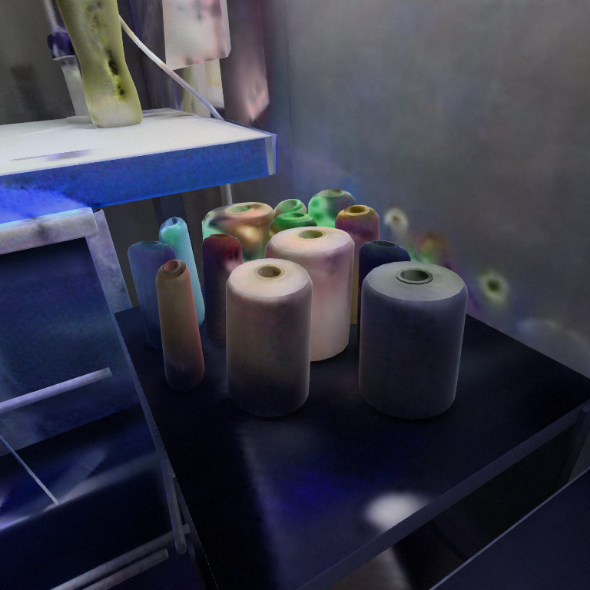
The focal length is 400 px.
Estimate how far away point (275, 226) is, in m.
0.342
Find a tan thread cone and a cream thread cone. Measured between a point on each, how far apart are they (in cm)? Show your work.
Tan thread cone: pixel (189, 369), depth ≈ 29.5 cm
Cream thread cone: pixel (260, 347), depth ≈ 24.9 cm
Gap in the image plane ≈ 6.1 cm
Depth gap = 29.5 − 24.9 = 4.6 cm
Total distance = √(gap in the image plane² + depth gap²) = √(6.1² + 4.6²) = 7.6 cm
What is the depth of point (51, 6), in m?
0.637
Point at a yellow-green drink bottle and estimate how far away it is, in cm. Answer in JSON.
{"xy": [113, 74], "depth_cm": 56.9}
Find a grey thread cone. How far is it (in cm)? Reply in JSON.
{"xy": [418, 336], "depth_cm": 22.9}
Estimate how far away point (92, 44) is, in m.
0.545
